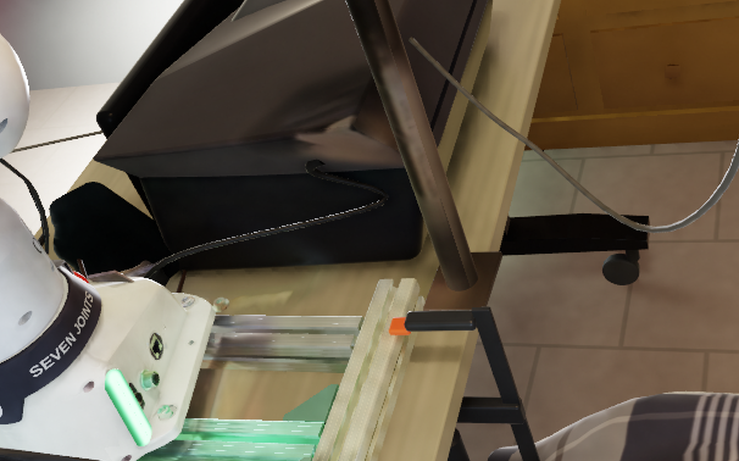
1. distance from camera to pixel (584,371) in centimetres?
182.2
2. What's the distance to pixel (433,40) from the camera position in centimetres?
94.6
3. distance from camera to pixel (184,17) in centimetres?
111.7
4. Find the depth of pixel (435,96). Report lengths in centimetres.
91.3
